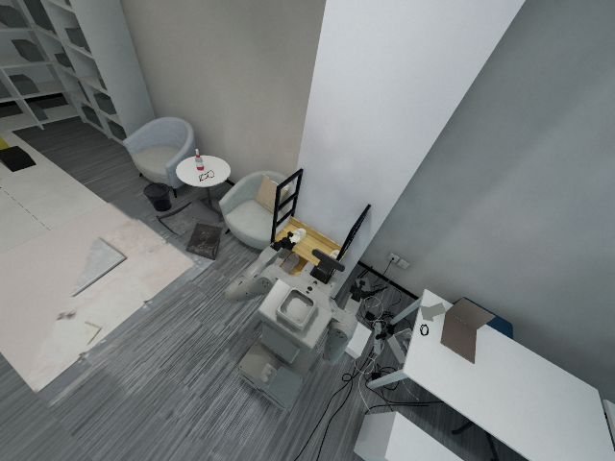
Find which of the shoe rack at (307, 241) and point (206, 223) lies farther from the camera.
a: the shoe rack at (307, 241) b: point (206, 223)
b
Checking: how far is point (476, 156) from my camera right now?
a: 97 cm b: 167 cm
b
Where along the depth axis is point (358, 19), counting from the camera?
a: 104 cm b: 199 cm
a
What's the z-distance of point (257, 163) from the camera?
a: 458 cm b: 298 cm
b
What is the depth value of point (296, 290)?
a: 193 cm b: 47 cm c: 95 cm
c
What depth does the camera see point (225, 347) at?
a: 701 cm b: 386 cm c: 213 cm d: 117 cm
c
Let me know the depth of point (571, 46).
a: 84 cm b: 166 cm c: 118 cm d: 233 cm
c
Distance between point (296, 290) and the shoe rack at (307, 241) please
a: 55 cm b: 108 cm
b
